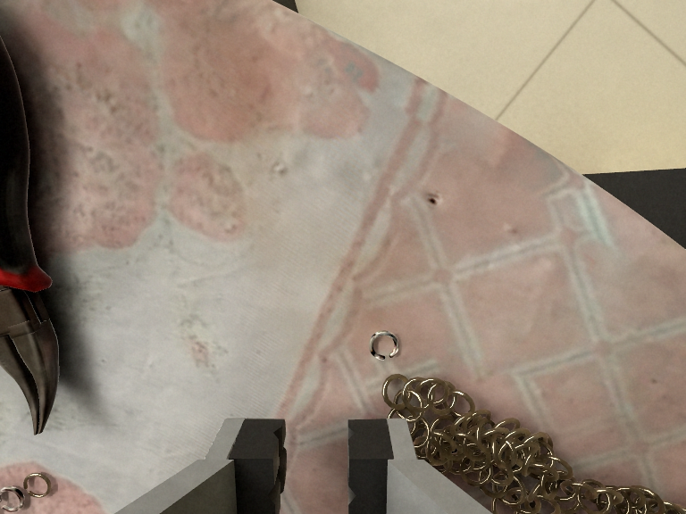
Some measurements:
1. Please report the distance between the lens and pixel (415, 463).
Around 8.1cm.
2. Give me the range from the camera to the jump ring chain near (509, 440).
Around 11.5cm.
3. Less than 5cm from the camera: is that where pixel (390, 481) is?
No.
4. From this vantage point, how far off is pixel (29, 380)?
Around 11.2cm.
5. Out of pixel (624, 177) and pixel (247, 501), which one is the farther away?
Pixel (624, 177).
6. Please tell me the depth of pixel (422, 494) as seen from the camera.
Around 7.3cm.
7. Can you measure pixel (390, 481) to the jump ring chain near (509, 440)?
Around 5.1cm.
8. how far away is pixel (415, 463) from pixel (624, 177)
Around 59.7cm.
